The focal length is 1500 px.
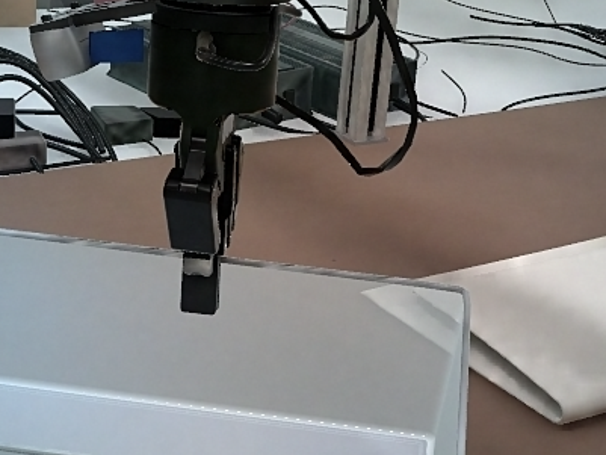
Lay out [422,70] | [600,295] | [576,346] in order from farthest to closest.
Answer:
[422,70]
[600,295]
[576,346]

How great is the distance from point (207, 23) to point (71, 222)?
0.544 meters

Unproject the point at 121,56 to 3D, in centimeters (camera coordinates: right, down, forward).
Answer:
(-10.2, -9.6, 84.5)

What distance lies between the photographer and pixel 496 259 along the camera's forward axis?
133.4cm

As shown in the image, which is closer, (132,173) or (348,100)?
(132,173)

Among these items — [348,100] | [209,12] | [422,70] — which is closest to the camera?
[209,12]

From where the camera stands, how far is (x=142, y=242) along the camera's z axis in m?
1.307

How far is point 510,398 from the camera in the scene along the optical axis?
3.553 ft

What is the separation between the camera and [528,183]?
5.041 ft

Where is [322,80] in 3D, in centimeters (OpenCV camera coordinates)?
(2.3, -16.8, 171.8)

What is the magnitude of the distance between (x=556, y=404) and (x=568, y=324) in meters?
0.105

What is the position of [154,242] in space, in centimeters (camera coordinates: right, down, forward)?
(-12.9, 1.3, 130.9)

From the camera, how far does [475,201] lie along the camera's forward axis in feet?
4.830

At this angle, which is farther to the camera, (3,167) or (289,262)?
(3,167)

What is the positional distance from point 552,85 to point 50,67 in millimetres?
1198

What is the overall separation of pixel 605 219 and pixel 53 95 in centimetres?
56.7

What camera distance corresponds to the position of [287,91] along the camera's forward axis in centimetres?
167.0

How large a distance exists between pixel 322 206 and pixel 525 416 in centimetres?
42.2

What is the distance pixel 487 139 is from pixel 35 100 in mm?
509

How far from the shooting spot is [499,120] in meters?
1.743

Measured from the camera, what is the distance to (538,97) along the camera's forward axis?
72.96 inches

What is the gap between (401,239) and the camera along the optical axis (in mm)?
1361
